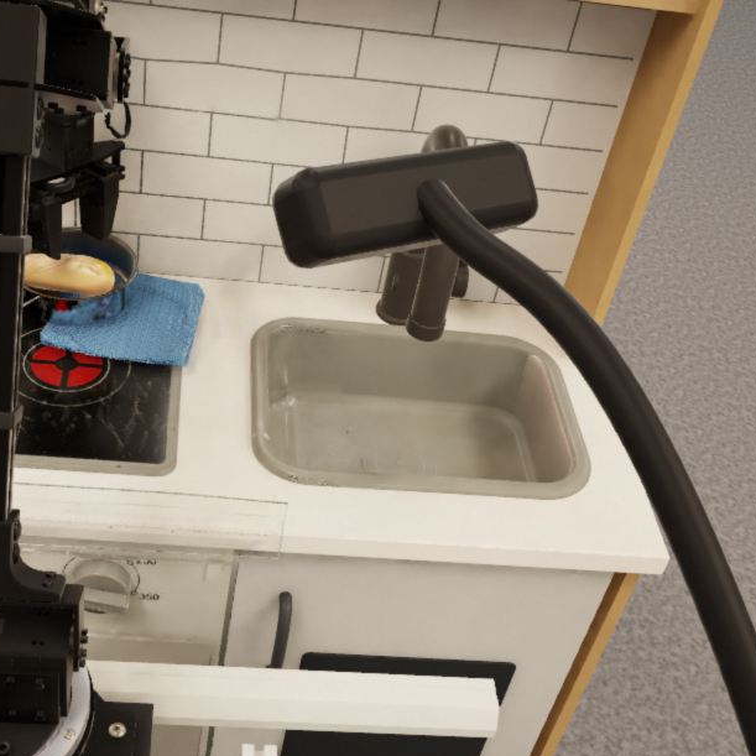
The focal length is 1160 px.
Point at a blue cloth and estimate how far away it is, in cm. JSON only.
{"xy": [161, 318], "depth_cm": 88.5}
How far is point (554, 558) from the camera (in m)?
0.768
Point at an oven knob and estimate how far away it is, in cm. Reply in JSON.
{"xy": [103, 592], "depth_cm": 76.2}
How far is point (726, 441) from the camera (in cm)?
189.9
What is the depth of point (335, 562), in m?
0.774
